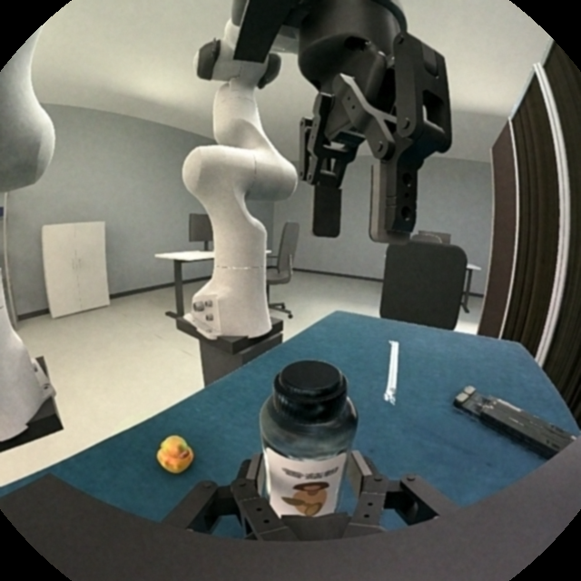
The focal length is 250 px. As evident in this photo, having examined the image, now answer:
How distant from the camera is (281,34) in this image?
0.405ft

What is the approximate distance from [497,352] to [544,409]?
0.241m

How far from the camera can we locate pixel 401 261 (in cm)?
116.6

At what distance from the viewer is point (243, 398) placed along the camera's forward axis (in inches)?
13.07

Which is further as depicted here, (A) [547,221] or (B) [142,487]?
(A) [547,221]

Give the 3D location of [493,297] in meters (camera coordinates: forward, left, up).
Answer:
(1.230, -1.290, -0.043)

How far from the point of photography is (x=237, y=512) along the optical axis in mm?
97

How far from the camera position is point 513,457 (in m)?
0.169

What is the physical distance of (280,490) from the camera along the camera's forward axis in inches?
4.90

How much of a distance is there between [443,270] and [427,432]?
1029mm

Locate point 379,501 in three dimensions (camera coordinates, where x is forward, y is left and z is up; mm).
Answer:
(81, -40, -96)

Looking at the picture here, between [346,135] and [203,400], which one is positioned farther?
[203,400]

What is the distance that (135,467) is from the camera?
180 mm

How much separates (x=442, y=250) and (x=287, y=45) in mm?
1141

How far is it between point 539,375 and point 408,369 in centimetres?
32.4

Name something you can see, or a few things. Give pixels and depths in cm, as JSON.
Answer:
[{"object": "small yellow toy duck", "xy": [175, 448], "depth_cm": 18.5}, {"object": "long dark bar", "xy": [480, 411], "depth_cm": 25.5}, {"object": "wrapped plastic straw", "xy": [394, 360], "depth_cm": 42.3}]

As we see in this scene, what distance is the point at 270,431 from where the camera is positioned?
11.8 cm

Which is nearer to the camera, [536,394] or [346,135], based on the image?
[346,135]
